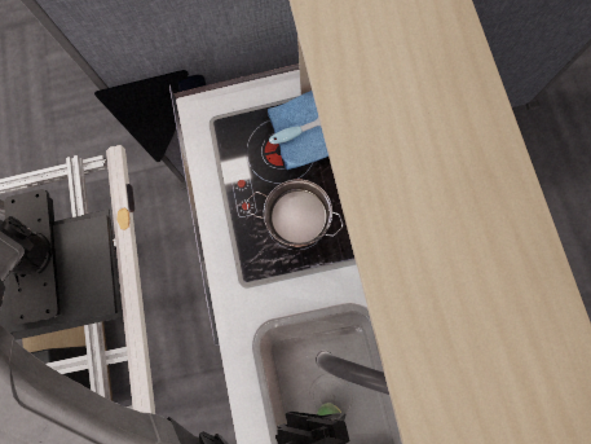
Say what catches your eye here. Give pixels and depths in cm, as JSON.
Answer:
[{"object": "silver pot", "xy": [291, 212], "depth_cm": 73.5}, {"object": "blue cloth", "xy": [303, 145], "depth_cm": 75.3}]

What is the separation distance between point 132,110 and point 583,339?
0.861 meters

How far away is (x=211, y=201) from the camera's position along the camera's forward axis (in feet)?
2.457

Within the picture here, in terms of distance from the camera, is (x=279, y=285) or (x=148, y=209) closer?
(x=279, y=285)

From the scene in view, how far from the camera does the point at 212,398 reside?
51.12 inches

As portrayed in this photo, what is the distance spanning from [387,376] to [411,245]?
0.245ft

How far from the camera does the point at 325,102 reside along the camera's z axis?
0.312 metres

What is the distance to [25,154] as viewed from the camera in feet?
4.803

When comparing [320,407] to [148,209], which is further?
[148,209]

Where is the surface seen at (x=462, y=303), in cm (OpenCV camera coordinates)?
(9.3, 4.5, 28.3)

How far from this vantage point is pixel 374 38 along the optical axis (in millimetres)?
320

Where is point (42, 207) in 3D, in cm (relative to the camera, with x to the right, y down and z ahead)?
(-39.1, -2.2, 72.3)

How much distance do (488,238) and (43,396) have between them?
0.313 meters

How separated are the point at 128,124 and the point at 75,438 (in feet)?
2.493

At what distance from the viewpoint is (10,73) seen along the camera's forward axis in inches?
60.12

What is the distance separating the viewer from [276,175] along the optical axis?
0.750m

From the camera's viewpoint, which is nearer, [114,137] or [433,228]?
[433,228]

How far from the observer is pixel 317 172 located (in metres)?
0.749
